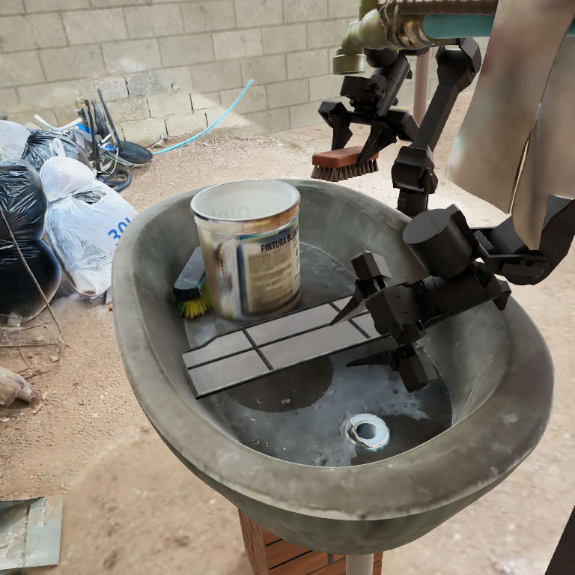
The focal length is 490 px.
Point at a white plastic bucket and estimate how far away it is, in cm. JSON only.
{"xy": [254, 278], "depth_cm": 77.7}
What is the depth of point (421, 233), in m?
0.53
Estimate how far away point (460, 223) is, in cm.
53.1
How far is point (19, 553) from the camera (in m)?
1.36
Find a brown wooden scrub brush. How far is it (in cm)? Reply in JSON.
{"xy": [335, 164], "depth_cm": 80.8}
